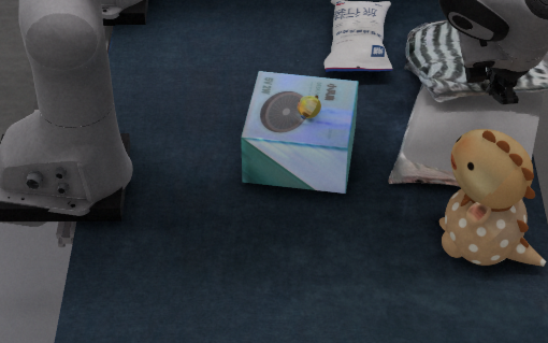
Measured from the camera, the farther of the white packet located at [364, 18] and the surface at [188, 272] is the white packet located at [364, 18].
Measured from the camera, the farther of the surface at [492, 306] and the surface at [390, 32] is the surface at [390, 32].
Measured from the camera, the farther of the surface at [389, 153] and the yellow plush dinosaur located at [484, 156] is the surface at [389, 153].
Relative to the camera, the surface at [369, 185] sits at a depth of 1.97 metres.
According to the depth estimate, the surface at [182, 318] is 1.77 metres from the camera.
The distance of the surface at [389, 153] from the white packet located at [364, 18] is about 0.31 metres.
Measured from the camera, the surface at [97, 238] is 1.89 metres away.
